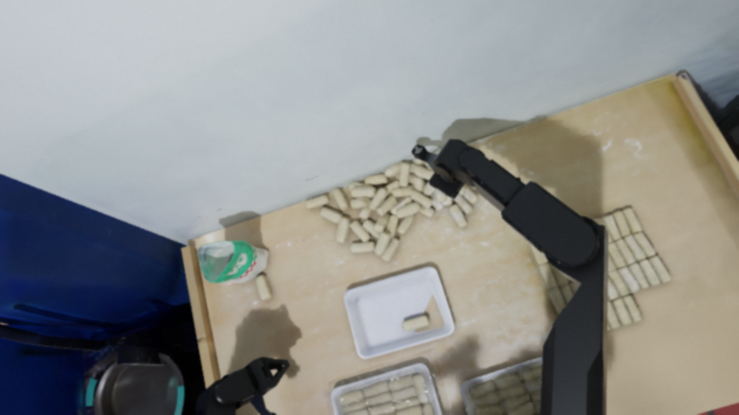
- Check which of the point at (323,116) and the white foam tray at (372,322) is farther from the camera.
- That would be the white foam tray at (372,322).
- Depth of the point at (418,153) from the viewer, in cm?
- About 111.5 cm.
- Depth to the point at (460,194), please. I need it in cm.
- I'd say 122.9 cm.
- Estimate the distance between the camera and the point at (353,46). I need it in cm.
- The camera is 78.6 cm from the point at (353,46).
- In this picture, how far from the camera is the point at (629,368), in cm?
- It's 109.1 cm away.
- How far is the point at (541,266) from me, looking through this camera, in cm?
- Maybe 116.4 cm.
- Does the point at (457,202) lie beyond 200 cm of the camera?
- No.
